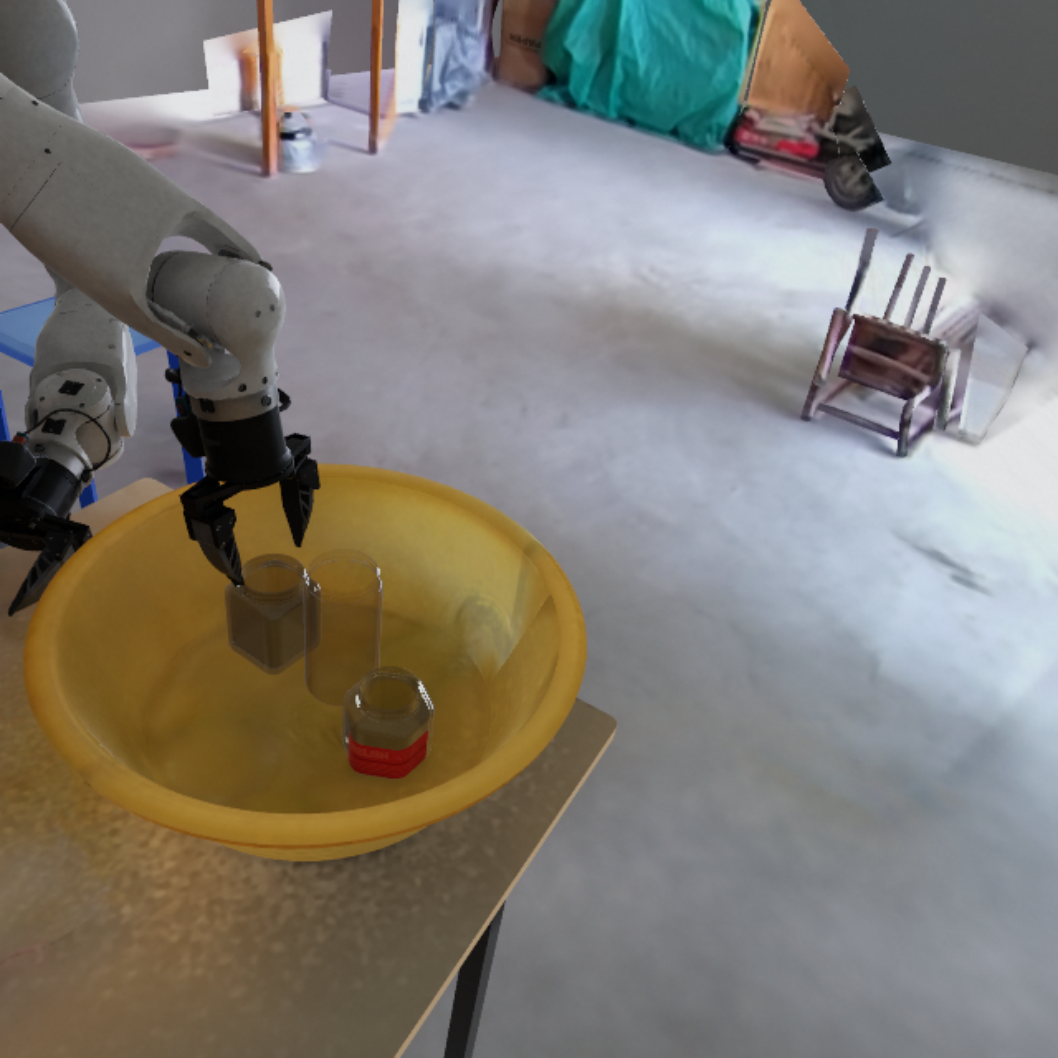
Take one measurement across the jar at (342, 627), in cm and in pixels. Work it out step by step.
Real size ≈ 7.3 cm
Edges: (304, 627), (381, 627)
Size in pixels = 381 − 304 = 77 px
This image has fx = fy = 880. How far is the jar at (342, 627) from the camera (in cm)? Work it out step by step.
Depth = focal length × real size / size in pixels = 880 × 7.3 / 77 = 83.4 cm
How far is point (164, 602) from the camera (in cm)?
88.3
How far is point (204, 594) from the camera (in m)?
0.924
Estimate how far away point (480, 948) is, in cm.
103.9
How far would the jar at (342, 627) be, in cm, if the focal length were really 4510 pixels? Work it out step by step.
Depth = focal length × real size / size in pixels = 4510 × 7.3 / 77 = 427.6 cm
